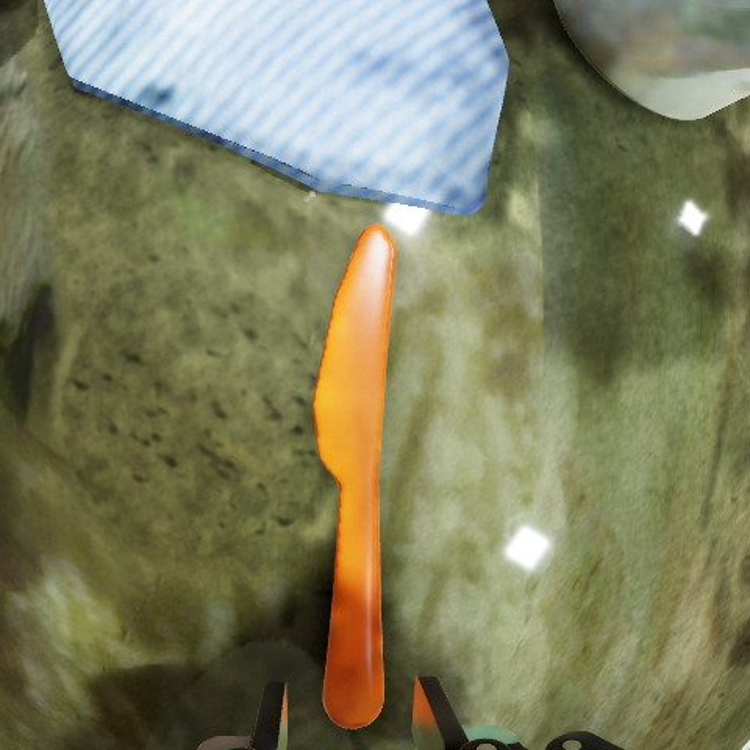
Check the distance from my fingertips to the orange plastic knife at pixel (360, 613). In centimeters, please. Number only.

3.1

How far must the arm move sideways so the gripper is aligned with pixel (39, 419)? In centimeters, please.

left by 10.5

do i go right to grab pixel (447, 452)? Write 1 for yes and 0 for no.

1

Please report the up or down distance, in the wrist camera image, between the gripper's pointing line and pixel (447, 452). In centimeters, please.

up by 7.7

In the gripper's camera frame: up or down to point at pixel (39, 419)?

up

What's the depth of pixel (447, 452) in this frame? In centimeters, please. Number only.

15.2

